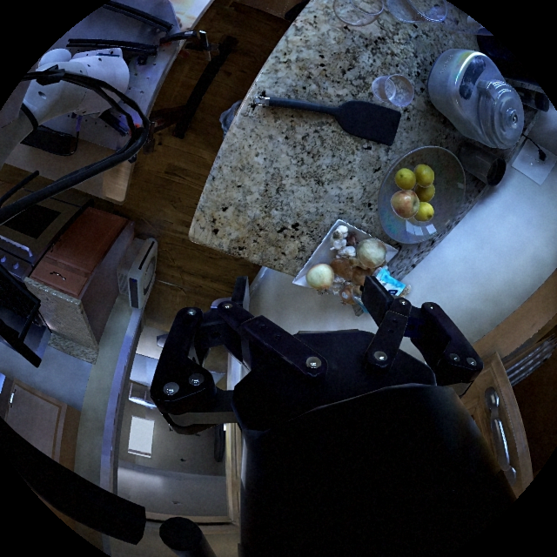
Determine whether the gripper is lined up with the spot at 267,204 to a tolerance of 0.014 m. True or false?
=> False
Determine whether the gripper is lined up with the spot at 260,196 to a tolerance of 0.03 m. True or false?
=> False
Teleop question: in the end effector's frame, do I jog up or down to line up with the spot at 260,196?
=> Up
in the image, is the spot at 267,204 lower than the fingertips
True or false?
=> False
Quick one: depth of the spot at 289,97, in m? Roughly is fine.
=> 0.37 m
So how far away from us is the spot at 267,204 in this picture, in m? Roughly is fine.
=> 0.57 m
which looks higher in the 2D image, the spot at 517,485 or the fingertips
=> The fingertips
